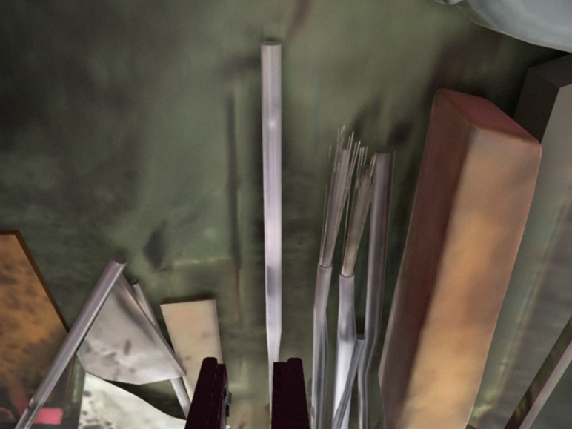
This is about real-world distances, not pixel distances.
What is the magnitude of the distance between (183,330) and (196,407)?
0.171 ft

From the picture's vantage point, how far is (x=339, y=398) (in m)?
0.170

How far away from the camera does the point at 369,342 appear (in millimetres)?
155

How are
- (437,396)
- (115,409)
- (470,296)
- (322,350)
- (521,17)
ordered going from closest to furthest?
(521,17), (470,296), (437,396), (322,350), (115,409)

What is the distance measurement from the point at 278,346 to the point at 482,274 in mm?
76

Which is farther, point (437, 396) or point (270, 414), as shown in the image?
point (270, 414)

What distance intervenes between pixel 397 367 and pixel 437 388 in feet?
0.043

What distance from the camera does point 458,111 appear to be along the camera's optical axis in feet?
0.326

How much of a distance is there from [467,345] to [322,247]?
4.7 cm

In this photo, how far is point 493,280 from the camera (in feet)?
0.360

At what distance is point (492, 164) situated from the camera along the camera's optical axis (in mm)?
94

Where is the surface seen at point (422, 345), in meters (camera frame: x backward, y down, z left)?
(-0.123, 0.035, -0.036)

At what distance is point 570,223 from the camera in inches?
4.39

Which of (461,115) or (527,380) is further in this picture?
(527,380)

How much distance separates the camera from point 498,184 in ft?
0.316

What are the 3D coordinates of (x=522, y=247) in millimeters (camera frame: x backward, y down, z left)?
(-117, 8, -60)

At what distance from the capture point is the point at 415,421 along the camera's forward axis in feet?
0.463
